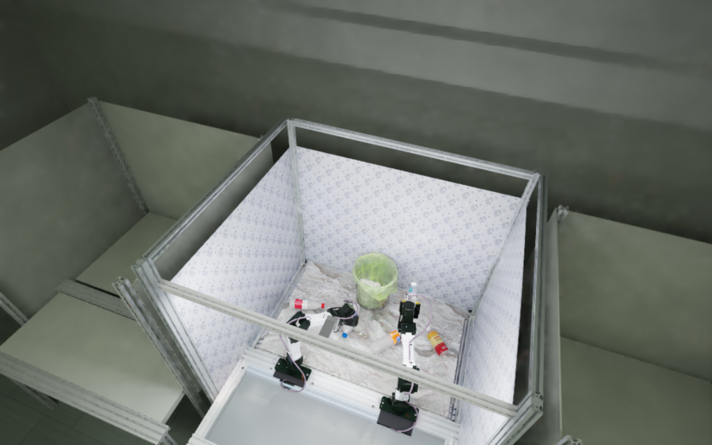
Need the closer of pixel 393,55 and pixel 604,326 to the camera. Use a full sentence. Of pixel 604,326 and pixel 393,55, the one nearer the lens is pixel 604,326.
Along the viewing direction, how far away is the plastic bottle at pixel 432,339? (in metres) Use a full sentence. Measured from the camera, the plastic bottle at pixel 432,339 is 2.29 metres away.
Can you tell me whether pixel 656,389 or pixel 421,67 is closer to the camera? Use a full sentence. The nearer to the camera, of pixel 656,389 and pixel 421,67, is pixel 656,389.
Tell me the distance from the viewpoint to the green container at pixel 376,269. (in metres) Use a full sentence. From the viewpoint of this photo, the green container at pixel 376,269 is 2.51 metres away.
